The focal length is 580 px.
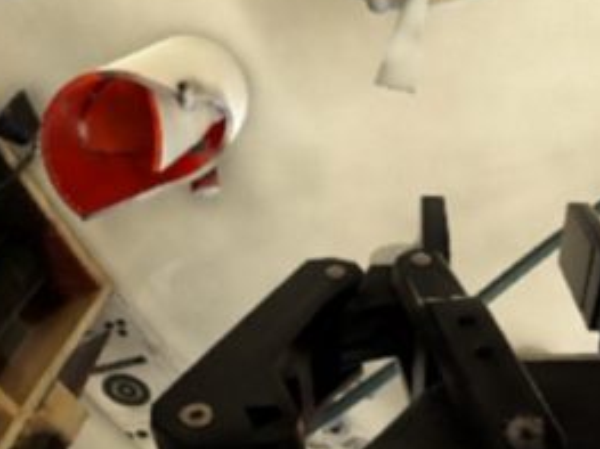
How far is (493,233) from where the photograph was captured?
1.245 ft

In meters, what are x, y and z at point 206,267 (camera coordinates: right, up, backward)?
(-0.071, -0.032, -0.437)

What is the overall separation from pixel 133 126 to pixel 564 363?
31.7 cm

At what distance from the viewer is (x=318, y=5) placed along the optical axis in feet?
1.085

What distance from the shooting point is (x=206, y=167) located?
0.340 meters

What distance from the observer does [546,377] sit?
89mm

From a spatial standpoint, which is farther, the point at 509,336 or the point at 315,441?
the point at 315,441

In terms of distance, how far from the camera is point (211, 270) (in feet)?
1.433

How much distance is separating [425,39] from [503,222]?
13.5 centimetres

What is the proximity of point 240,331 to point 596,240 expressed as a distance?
92 millimetres

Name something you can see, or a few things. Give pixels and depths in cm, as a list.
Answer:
- long white strip [404, 60]: 19.0 cm

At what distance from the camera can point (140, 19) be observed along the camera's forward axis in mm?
354

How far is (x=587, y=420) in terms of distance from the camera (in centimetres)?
7.7

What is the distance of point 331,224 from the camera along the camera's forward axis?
399 millimetres

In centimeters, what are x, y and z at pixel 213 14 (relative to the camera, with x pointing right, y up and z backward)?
(-5.7, 13.0, -34.5)

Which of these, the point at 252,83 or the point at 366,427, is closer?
the point at 252,83

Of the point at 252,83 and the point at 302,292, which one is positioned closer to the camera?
the point at 302,292

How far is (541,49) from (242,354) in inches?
11.64
